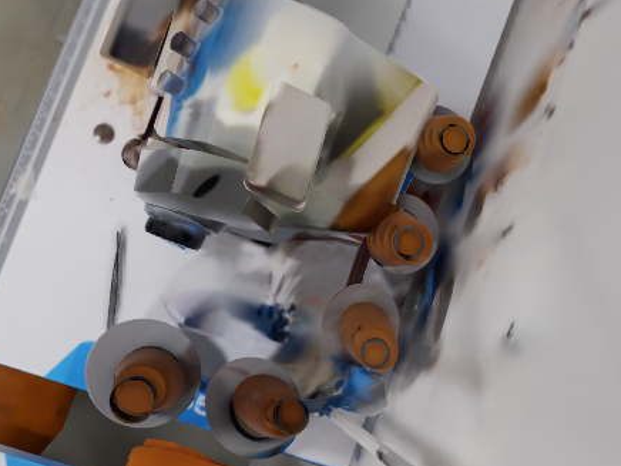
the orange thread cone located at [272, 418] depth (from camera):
65.4 cm
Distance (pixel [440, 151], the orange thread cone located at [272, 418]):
32.4 cm
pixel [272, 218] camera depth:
69.0 cm
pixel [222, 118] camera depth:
68.8 cm
